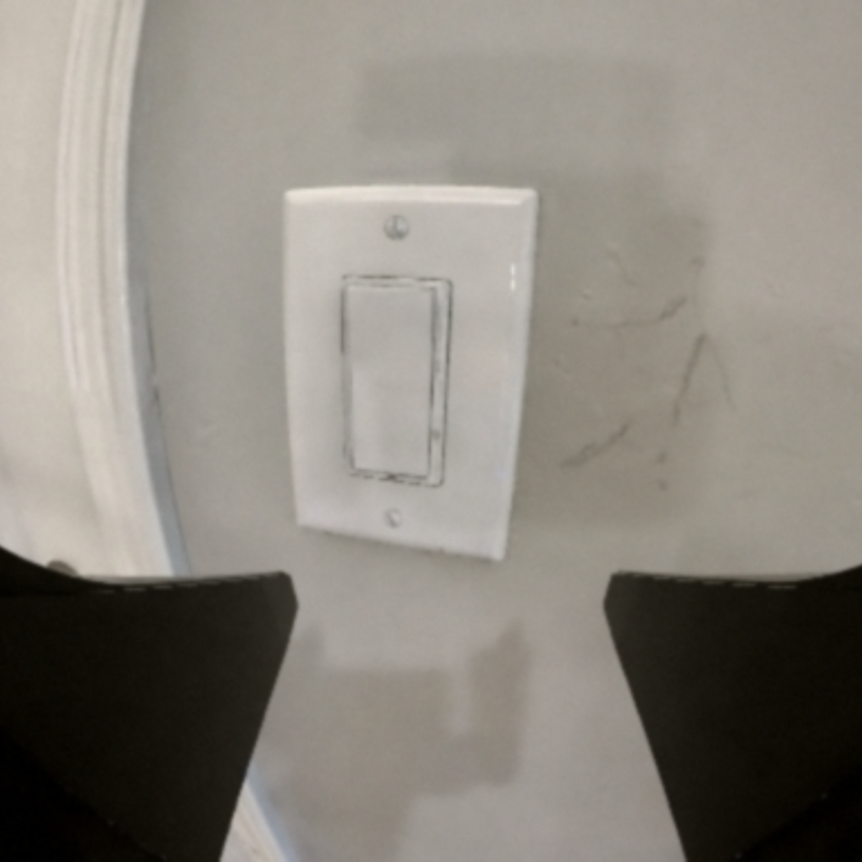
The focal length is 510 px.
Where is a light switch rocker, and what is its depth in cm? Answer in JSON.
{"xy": [391, 389], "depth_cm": 15.7}
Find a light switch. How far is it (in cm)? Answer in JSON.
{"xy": [472, 315], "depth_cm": 14.5}
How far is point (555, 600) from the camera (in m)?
0.18
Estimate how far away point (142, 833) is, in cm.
4.2
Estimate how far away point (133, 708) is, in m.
0.05
